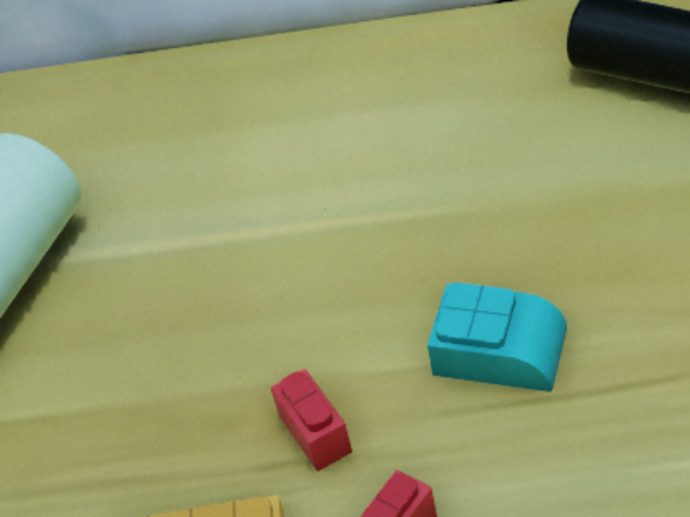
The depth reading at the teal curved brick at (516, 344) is 578 millimeters.
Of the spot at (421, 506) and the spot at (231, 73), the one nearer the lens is the spot at (421, 506).
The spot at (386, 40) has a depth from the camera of 732 millimeters.
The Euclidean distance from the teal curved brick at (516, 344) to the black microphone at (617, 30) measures 167 millimeters.
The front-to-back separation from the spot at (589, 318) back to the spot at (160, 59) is 143 millimeters.
